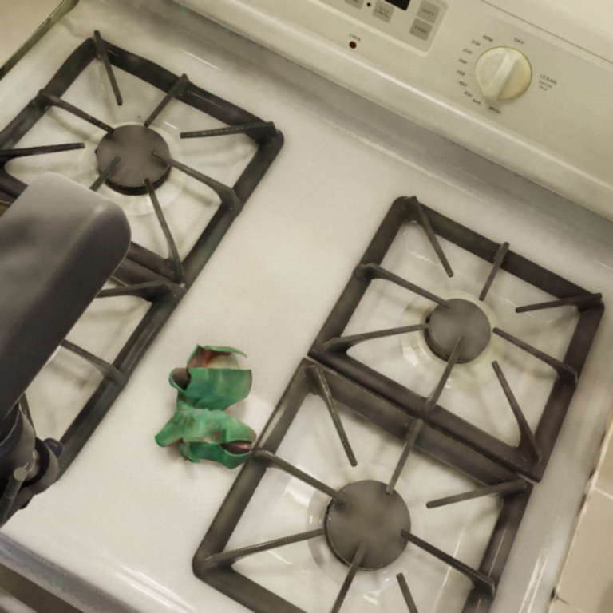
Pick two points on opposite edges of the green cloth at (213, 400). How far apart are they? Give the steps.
True size ~ 10.5 cm
Opposite edges: (201, 458), (225, 346)
Size in pixels = sqrt((225 - 201)**2 + (458 - 346)**2) = 115 px
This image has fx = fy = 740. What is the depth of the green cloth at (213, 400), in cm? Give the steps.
Depth = focal length * true size / size in pixels = 740 * 10.5 / 115 = 67.6 cm
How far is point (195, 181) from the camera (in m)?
0.840
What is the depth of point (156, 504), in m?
0.668
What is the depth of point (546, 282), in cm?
81.6
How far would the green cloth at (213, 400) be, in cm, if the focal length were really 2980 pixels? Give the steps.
Depth = focal length * true size / size in pixels = 2980 * 10.5 / 115 = 272.1 cm
